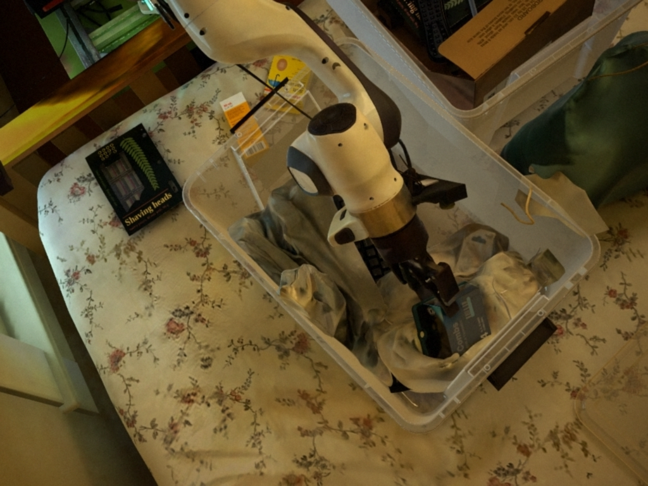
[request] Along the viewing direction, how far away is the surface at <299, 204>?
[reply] approx. 1.30 m
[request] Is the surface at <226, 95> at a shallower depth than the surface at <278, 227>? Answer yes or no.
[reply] no
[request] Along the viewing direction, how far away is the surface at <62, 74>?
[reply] approx. 2.64 m
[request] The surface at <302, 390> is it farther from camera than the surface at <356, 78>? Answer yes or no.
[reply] yes
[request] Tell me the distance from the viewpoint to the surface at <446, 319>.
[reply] approx. 1.17 m
